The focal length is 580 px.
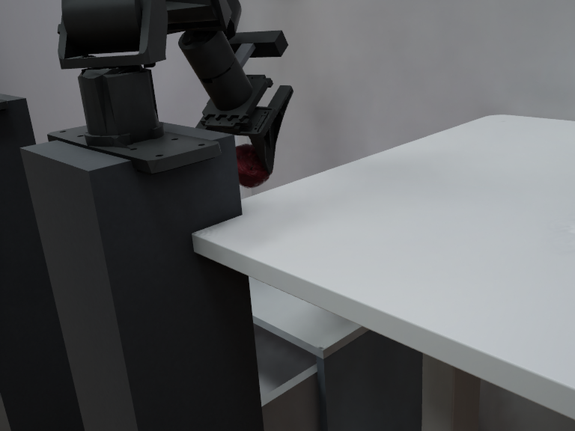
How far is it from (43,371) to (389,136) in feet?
2.422

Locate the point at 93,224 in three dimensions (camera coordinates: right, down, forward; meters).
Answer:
(-0.153, 0.007, 0.460)

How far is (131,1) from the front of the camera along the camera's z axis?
0.475 metres

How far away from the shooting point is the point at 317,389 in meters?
0.860

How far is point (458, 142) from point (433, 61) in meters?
0.282

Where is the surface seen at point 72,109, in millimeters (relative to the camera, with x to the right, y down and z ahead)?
(-786, -388, 2141)

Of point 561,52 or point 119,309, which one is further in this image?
point 561,52

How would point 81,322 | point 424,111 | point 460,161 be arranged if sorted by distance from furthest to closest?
1. point 424,111
2. point 460,161
3. point 81,322

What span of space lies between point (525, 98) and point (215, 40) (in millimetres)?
482

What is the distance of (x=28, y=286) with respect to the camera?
0.937 meters

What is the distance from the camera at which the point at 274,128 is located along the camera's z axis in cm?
81.4

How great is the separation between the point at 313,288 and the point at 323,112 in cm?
83.4

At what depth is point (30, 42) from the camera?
2250 millimetres

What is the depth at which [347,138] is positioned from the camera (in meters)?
1.173

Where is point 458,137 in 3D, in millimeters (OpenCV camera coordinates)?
(229, -105, 783)

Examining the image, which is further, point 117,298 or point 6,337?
point 6,337

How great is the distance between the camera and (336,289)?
15.69 inches

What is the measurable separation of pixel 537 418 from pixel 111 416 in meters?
0.791

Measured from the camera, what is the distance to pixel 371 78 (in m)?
1.087

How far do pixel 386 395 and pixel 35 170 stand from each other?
680mm

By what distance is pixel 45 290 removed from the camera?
957mm

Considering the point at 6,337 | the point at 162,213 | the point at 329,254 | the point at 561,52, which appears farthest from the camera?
the point at 6,337
